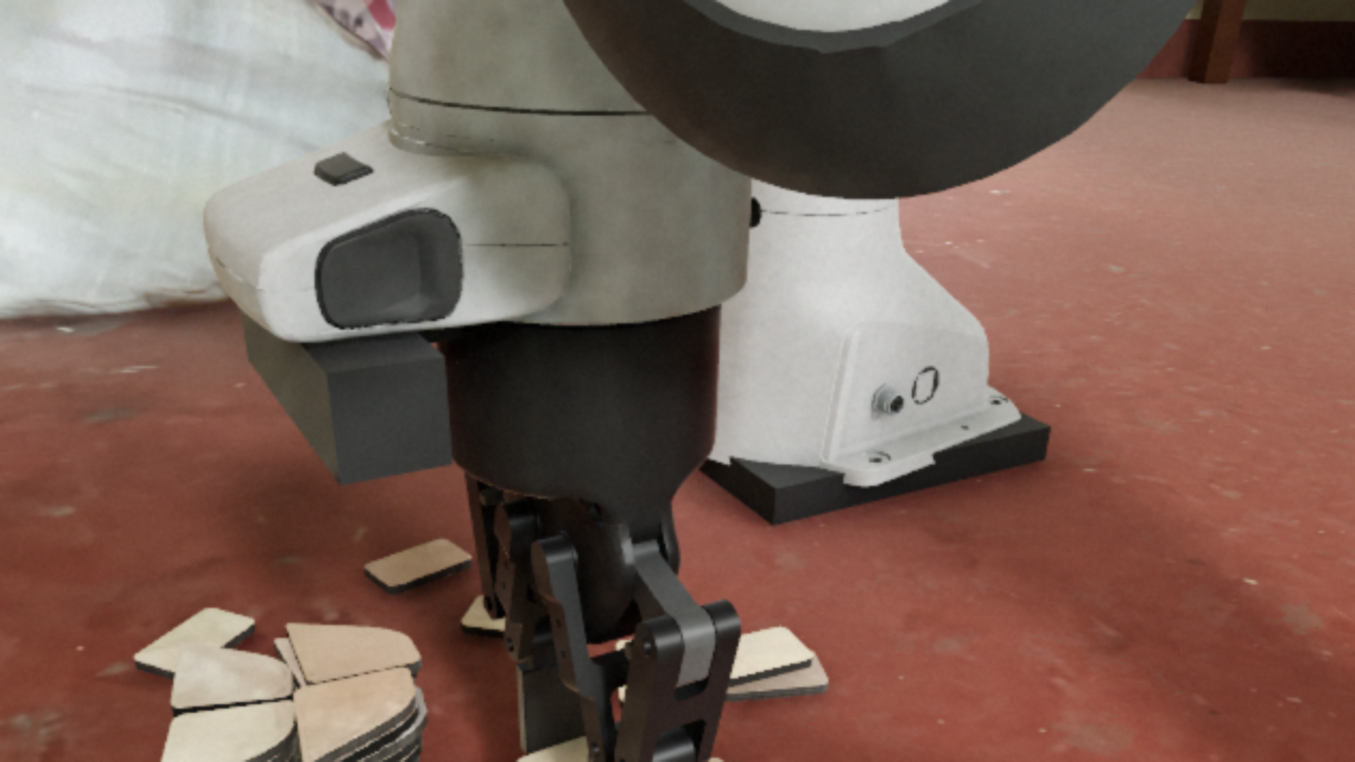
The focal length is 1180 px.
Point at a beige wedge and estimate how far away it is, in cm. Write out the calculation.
Pixel: (356, 705)
Edge pixels: (297, 732), (414, 707)
Span in the image = sqrt((414 - 297)^2 + (732 - 707)^2) = 120 px
Actual span ≈ 4.0 cm
Distance from the camera = focal length * actual span / span in the image = 1180 * 4.0 / 120 = 39.3 cm
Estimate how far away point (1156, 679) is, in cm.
53.0
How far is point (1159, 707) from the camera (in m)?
0.511
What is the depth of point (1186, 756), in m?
0.482
